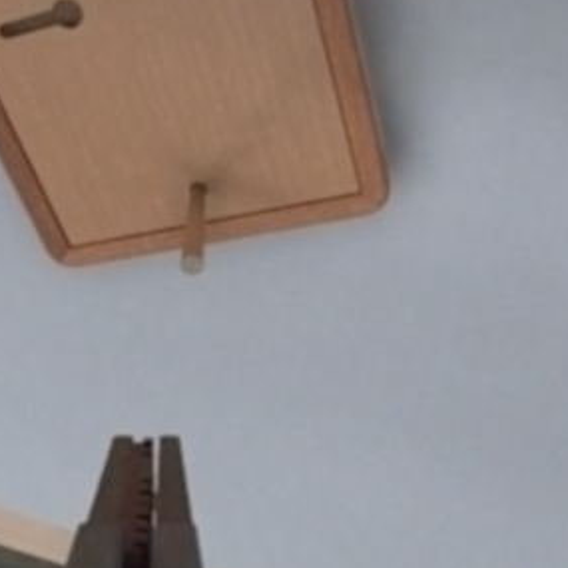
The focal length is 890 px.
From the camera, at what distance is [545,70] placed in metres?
0.28

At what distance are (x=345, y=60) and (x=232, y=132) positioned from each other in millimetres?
41

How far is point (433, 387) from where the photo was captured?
0.36 m

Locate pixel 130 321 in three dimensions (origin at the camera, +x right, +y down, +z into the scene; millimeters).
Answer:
(-62, 15, 353)

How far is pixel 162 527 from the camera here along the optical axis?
0.13 m

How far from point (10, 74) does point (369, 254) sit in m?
0.14

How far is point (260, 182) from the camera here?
0.28 m

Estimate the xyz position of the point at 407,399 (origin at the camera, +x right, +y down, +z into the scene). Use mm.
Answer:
(49, 47, 364)

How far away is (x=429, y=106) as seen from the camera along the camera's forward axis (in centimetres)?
28.7

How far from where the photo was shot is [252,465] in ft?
1.31

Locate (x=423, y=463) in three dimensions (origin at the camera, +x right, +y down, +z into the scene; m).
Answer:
(0.058, 0.077, 0.386)

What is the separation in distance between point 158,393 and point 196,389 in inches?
0.68

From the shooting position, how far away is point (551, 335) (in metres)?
0.34

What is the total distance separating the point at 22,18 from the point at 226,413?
187 millimetres

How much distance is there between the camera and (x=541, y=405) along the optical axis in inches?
14.16

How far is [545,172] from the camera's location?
298mm
